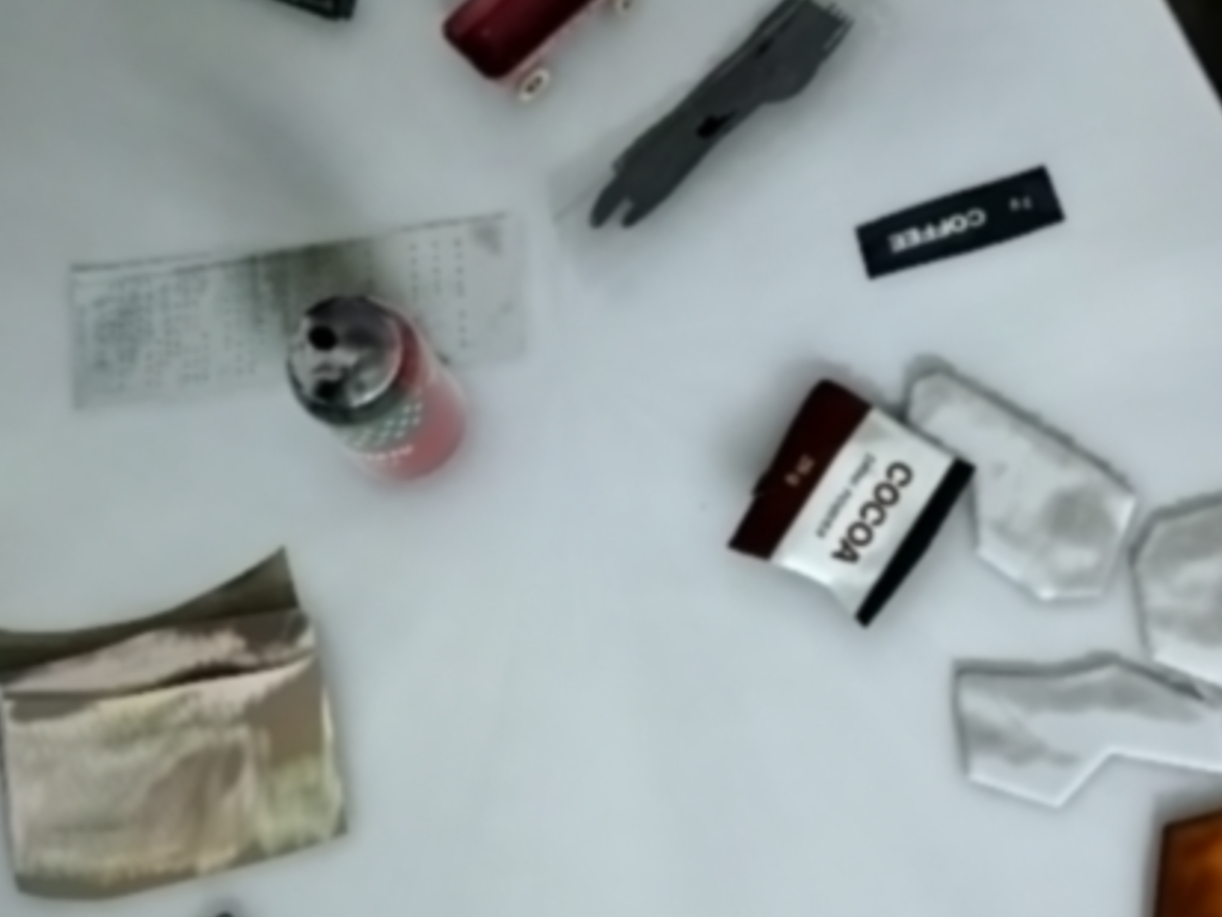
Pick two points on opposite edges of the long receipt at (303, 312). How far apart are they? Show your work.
Real size: about 24.5 cm
Opposite edges: (74, 341), (521, 285)
Size in the image = sqrt((521 - 74)^2 + (341 - 285)^2) = 450 px
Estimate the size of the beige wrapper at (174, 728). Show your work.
Real size: about 16.9 cm
Opposite edges: (0, 770), (326, 692)
Size in the image = sqrt((326 - 0)^2 + (770 - 692)^2) = 335 px
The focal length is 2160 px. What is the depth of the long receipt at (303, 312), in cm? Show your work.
Distance from the camera = focal length * real size / size in the image = 2160 * 24.5 / 450 = 117.6 cm
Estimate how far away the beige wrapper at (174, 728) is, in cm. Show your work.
Distance from the camera = focal length * real size / size in the image = 2160 * 16.9 / 335 = 109.0 cm
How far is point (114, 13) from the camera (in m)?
1.234
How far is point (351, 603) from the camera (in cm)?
110.7
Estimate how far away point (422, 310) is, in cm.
115.3
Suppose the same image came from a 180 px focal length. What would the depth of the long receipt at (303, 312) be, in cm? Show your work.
Distance from the camera = focal length * real size / size in the image = 180 * 24.5 / 450 = 9.8 cm
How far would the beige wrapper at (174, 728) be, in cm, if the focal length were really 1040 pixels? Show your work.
Distance from the camera = focal length * real size / size in the image = 1040 * 16.9 / 335 = 52.5 cm
